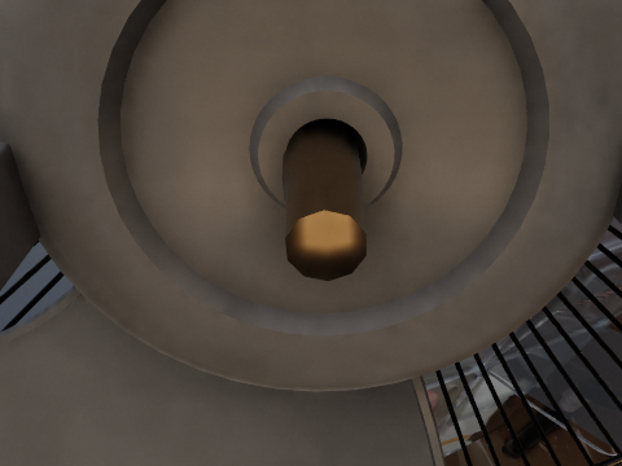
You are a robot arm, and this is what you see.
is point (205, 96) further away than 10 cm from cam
No.
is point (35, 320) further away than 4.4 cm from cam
Yes.
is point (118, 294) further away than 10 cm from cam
No.
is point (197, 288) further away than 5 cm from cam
Yes.
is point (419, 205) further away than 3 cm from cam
Yes.
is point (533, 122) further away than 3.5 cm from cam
Yes.
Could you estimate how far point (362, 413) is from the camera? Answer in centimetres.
10.4 cm.
